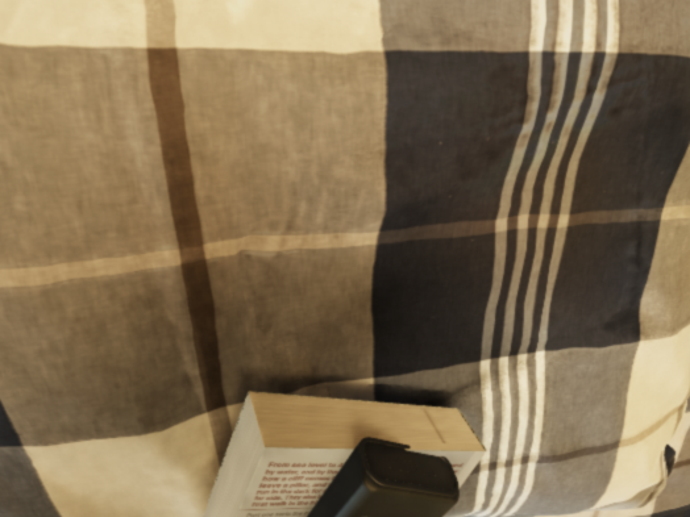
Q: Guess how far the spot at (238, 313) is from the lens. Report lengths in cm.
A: The camera is 22cm from the spot at (238, 313).
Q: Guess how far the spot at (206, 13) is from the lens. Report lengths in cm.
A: The camera is 18cm from the spot at (206, 13).
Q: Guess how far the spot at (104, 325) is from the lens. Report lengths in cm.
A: The camera is 20cm from the spot at (104, 325).
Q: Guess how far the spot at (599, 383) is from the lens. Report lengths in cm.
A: The camera is 29cm from the spot at (599, 383).
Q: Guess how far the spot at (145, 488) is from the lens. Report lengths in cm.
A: The camera is 24cm from the spot at (145, 488).
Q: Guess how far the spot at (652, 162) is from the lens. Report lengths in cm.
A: The camera is 25cm from the spot at (652, 162).
